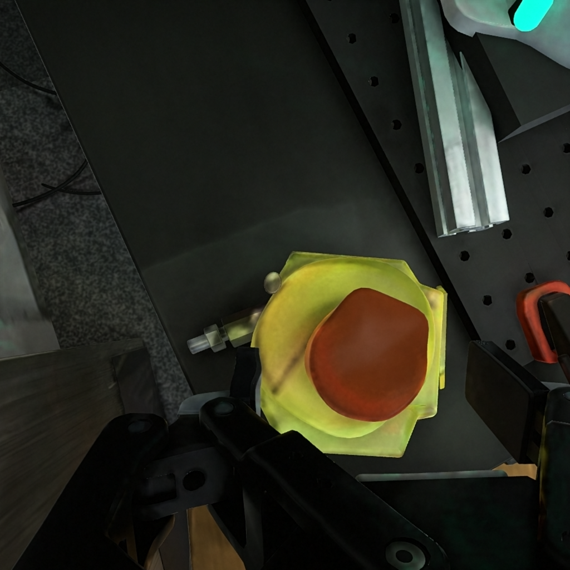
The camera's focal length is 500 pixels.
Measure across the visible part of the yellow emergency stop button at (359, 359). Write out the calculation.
Physical span: about 8.6 cm
Edges: (267, 274), (424, 418)
Span in the image = sqrt((424 - 267)^2 + (418 - 274)^2) = 213 px
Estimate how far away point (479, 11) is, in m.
0.213
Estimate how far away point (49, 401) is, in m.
0.534
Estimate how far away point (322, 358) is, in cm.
16.2
